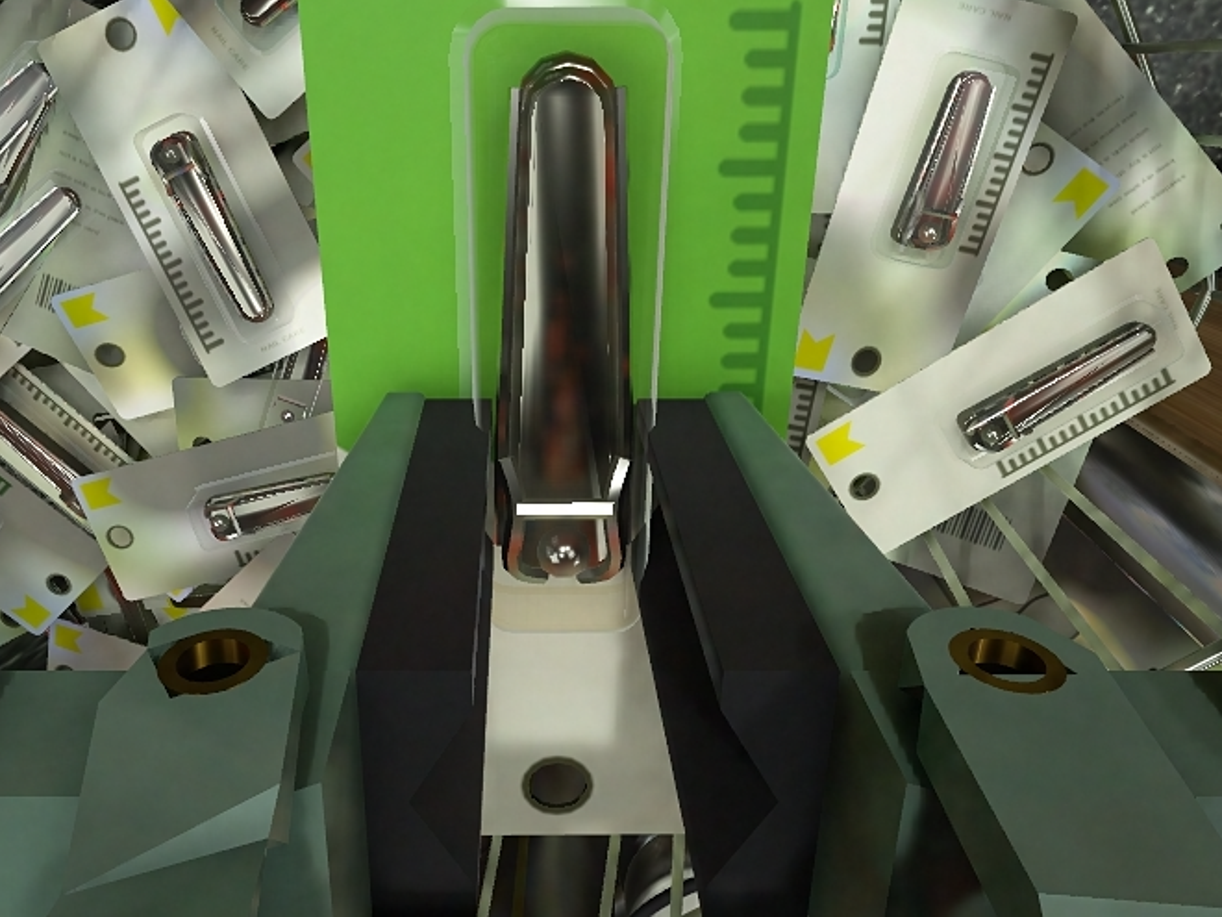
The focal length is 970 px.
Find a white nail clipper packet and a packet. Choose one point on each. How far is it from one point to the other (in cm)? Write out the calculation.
White nail clipper packet: pixel (1037, 412), depth ≈ 30.2 cm
Packet: pixel (945, 188), depth ≈ 28.0 cm
Gap across the image ≈ 7.5 cm
Depth gap = 30.2 − 28.0 = 2.2 cm
Total distance = √(gap across the image² + depth gap²) = √(7.5² + 2.2²) = 7.8 cm
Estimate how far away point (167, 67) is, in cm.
30.6
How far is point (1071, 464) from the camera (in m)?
0.327
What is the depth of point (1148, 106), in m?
0.306
